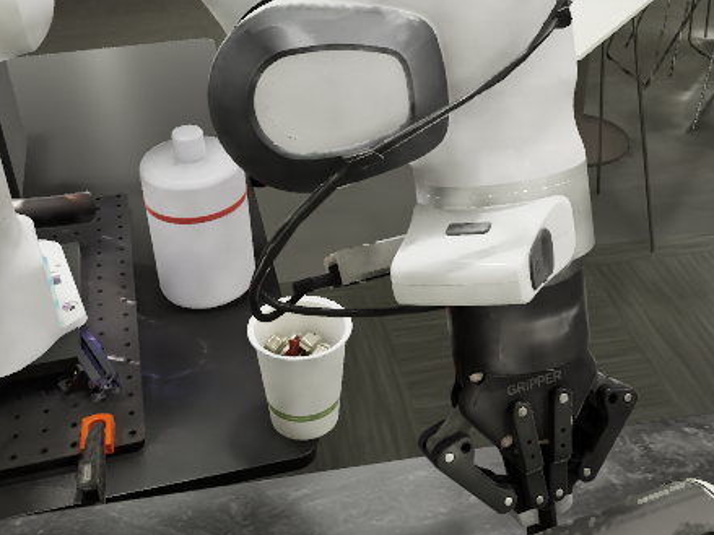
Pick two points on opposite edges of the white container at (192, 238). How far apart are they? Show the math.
Physical span ≈ 19.9 cm
Opposite edges: (184, 125), (214, 307)
Apparent span = sqrt((214 - 184)^2 + (307 - 125)^2) = 184 px
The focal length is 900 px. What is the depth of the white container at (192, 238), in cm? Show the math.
Distance from the camera = focal length * physical span / apparent span = 900 * 19.9 / 184 = 97.3 cm
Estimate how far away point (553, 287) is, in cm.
44.5
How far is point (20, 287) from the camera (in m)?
0.826
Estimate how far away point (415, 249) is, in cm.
41.4
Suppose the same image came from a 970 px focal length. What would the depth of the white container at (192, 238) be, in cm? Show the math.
Distance from the camera = focal length * physical span / apparent span = 970 * 19.9 / 184 = 104.9 cm
